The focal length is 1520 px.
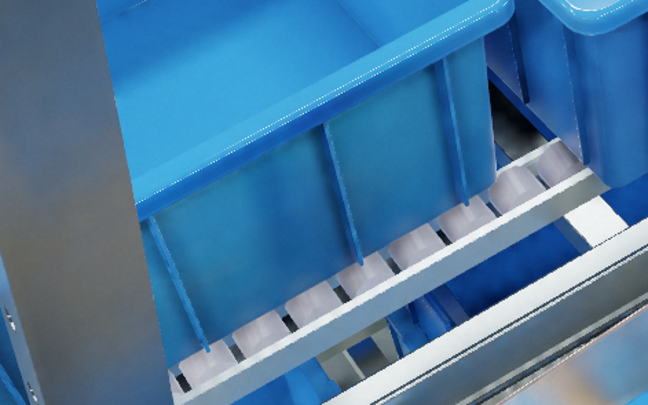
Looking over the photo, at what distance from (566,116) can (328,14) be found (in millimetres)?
225

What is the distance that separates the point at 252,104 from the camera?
3.478 ft

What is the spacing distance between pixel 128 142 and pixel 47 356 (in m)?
0.460

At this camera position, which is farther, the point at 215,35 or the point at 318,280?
the point at 215,35

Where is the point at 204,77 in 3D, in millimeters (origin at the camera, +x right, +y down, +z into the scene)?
(-85, -89, 1086)

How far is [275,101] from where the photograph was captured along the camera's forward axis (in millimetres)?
1058

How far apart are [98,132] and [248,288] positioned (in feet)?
1.247

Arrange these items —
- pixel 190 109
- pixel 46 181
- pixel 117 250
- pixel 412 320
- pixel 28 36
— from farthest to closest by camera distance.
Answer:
pixel 412 320, pixel 190 109, pixel 117 250, pixel 46 181, pixel 28 36

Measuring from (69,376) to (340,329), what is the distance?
0.347 m

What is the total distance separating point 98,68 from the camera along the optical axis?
0.529m

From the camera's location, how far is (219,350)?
94.0 centimetres

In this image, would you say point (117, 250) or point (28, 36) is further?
point (117, 250)

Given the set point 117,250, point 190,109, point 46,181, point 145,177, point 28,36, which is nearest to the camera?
point 28,36

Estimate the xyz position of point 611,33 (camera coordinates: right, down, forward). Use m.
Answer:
(0.162, -0.095, 0.855)

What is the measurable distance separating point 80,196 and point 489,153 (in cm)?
43.3

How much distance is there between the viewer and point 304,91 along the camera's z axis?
0.831 metres

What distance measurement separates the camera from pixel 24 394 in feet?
2.887

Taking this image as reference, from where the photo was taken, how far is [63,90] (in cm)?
52.8

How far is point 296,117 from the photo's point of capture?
0.821 meters

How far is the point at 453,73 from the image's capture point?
0.883 metres

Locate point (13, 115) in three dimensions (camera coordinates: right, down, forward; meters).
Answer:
(-0.107, -0.030, 0.524)

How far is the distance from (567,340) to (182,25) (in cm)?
40.5

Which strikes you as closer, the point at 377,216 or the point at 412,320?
the point at 377,216
